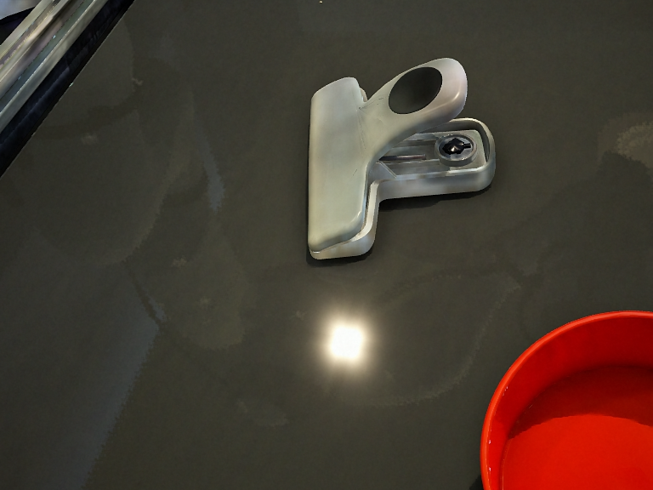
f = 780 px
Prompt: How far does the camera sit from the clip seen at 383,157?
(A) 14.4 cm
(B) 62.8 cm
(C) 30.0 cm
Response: C

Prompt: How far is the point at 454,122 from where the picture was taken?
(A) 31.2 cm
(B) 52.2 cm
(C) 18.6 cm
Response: A

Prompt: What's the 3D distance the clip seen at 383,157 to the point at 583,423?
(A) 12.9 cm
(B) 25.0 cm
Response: A

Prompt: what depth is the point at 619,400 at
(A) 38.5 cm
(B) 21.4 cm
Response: B

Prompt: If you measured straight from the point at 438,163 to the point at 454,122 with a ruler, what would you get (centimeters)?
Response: 2.2 cm

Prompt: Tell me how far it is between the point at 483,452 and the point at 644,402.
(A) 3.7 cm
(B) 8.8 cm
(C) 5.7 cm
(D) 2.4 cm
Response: C

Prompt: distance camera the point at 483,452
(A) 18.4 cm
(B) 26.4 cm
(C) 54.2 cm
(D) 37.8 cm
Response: A

